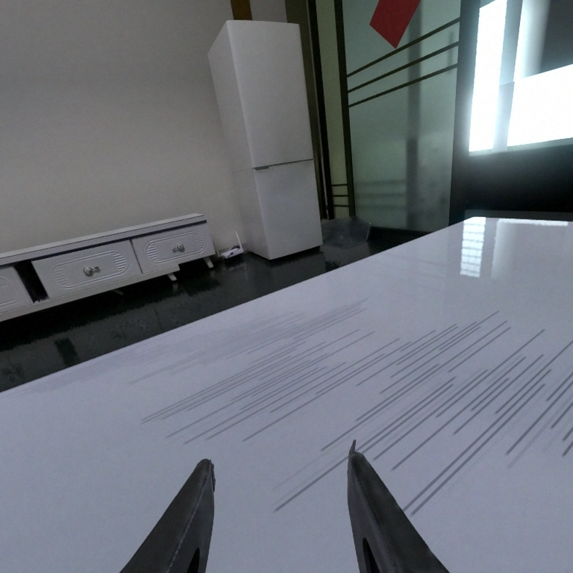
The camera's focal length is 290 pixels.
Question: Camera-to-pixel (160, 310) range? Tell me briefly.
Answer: Roughly 1.80 m from the viewpoint.

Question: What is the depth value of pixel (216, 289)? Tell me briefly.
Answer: Roughly 2.01 m from the viewpoint.

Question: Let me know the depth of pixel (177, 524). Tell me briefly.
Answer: Depth: 0.06 m.

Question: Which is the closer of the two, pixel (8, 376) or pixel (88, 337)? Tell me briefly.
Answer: It looks like pixel (8, 376) is nearer.

